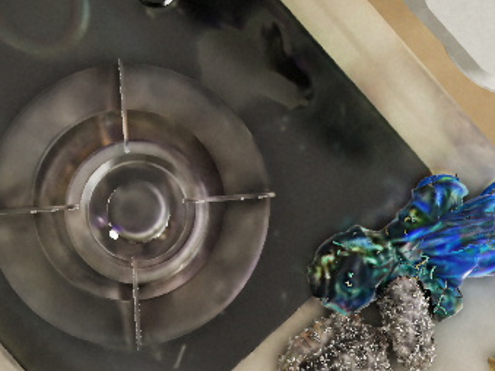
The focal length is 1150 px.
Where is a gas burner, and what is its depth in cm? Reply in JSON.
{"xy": [21, 148], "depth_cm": 101.5}
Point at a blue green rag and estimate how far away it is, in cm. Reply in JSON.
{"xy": [441, 227], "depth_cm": 106.4}
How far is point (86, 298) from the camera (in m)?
1.019
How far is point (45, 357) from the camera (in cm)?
104.5
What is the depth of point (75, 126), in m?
1.056
